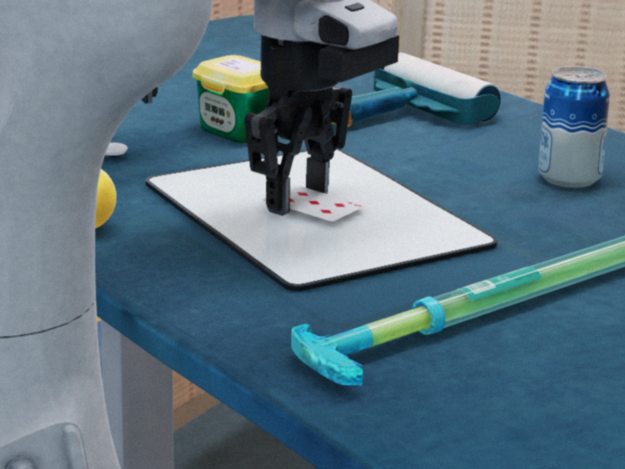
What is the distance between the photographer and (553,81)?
1497 millimetres

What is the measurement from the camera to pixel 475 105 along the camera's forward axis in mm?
1685

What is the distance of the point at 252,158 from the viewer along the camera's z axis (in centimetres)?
137.9

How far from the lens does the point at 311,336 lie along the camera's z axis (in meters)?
1.140

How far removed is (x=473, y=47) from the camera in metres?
2.054

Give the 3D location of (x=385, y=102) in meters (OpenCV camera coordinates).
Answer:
(0.082, -0.149, 1.697)

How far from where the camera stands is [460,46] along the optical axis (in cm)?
205.6

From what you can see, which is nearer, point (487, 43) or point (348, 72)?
point (348, 72)

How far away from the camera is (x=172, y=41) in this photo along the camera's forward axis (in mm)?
778

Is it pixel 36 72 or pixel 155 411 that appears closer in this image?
pixel 36 72

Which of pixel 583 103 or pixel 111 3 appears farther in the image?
pixel 583 103

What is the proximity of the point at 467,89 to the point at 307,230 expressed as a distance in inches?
15.74

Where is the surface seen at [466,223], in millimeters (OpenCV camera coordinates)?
(145, -10, 1408)

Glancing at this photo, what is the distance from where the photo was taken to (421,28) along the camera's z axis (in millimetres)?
2048

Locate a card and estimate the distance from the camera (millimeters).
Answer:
(321, 206), 1422 millimeters

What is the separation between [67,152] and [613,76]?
53.56 inches

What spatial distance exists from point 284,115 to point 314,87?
38 millimetres

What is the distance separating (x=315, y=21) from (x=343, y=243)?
19.9 cm

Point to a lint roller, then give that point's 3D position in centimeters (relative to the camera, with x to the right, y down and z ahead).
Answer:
(408, 76), at (11.4, -18.6, 177.0)
